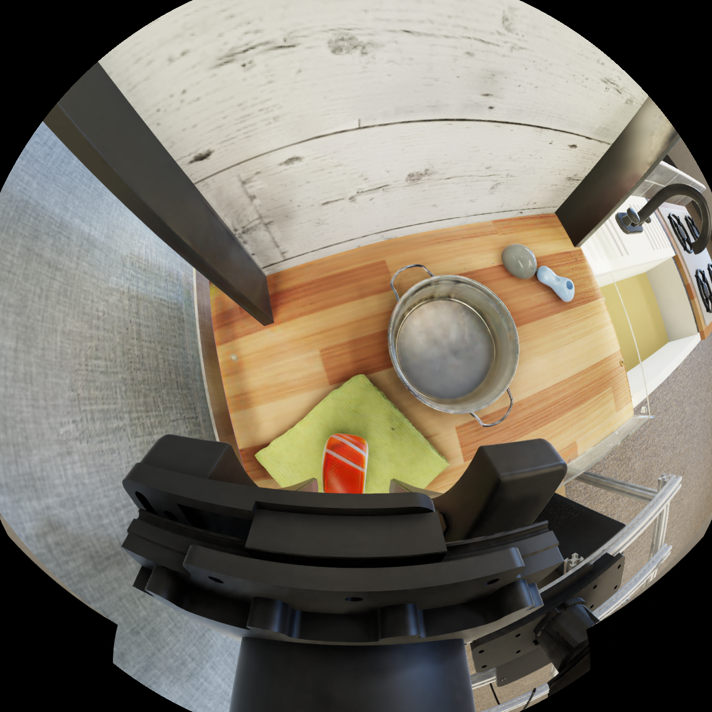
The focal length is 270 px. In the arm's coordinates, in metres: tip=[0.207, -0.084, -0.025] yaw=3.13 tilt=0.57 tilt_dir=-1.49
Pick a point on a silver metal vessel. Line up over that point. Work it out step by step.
Silver metal vessel: pixel (428, 342)
Spot straight below the gripper: (354, 482)
Gap right in the image ≈ 0.054 m
Gap up in the image ≈ 0.096 m
Image right, in the arm's axes = (cos(yaw), sin(yaw)) = (cos(3.13), sin(3.13)) = (-1.000, 0.012)
Image up, in the arm's axes = (-sin(yaw), cos(yaw)) = (-0.012, -1.000)
Move = gap right × image right + gap up × image up = 0.054 × (-1.000, 0.012) + 0.096 × (-0.012, -1.000) = (-0.055, -0.095) m
Goal = tip + move = (0.207, -0.084) + (-0.055, -0.095) = (0.152, -0.179) m
Length of the move = √((-0.055)² + (-0.095)²) = 0.110 m
Lined up to begin with (within 0.02 m)? 0.110 ≥ 0.02, so no
